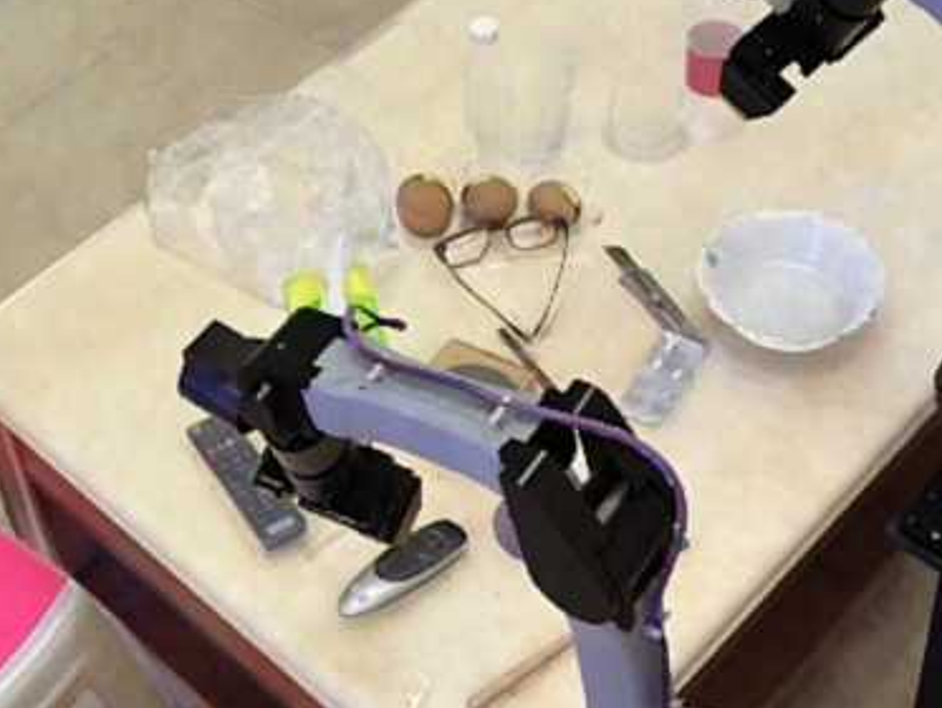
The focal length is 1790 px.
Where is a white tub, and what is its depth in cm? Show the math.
Location: (809, 292)
Endpoints: (697, 280), (886, 280)
Size in the image = 886 − 697 = 189 px
Actual size ≈ 17.7 cm
Distance from the camera = focal length × actual size ÷ size in the image = 1790 × 17.7 ÷ 189 = 167.6 cm
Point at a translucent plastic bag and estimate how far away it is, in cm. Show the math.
Location: (228, 206)
Endpoints: (161, 249), (382, 141)
Size in the image = √((382 − 161)² + (249 − 141)²) = 246 px
Actual size ≈ 26.4 cm
Distance from the camera = focal length × actual size ÷ size in the image = 1790 × 26.4 ÷ 246 = 192.1 cm
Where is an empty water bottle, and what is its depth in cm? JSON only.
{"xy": [486, 112], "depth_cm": 185.4}
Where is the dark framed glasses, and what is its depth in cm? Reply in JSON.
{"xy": [539, 226], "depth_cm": 184.9}
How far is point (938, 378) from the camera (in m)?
1.533
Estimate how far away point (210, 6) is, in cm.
297.6
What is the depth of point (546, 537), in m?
1.111
